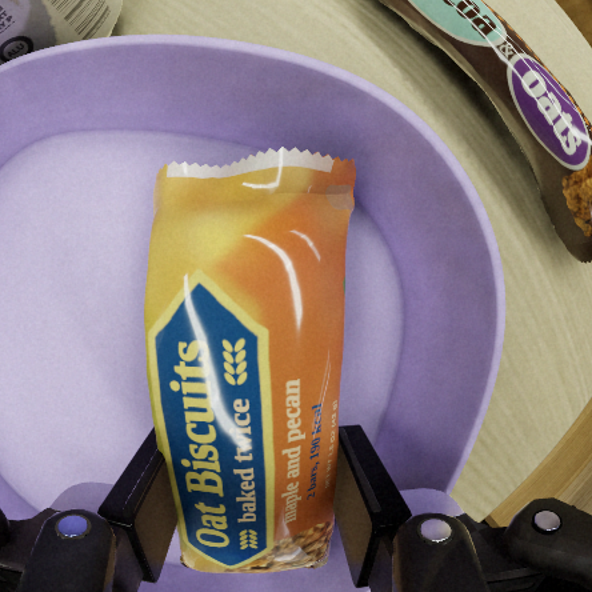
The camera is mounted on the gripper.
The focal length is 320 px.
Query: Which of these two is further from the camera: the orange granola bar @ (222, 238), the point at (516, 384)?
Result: The point at (516, 384).
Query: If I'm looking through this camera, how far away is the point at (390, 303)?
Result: 87 mm.
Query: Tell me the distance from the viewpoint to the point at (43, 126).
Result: 63 mm.
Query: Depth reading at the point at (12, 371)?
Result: 75 mm.
